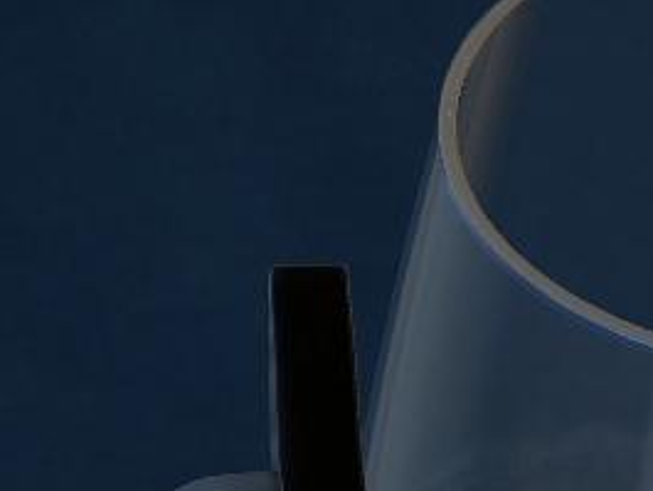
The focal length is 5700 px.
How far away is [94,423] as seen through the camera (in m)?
0.676

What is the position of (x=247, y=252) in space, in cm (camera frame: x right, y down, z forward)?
(-1.0, 0.1, 70.0)

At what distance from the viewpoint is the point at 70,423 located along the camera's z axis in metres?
0.677

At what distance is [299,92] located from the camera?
72.5cm

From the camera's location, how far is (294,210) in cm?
70.6

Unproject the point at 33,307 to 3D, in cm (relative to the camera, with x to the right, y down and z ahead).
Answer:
(-3.6, 0.8, 69.4)

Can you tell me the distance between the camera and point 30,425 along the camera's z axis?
67.7 centimetres

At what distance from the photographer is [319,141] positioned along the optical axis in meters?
0.717

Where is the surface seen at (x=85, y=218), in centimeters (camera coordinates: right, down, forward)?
(-3.0, -0.3, 70.7)

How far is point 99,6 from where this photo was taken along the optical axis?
2.432 ft

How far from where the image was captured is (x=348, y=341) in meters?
0.512

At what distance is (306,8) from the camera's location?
739 mm
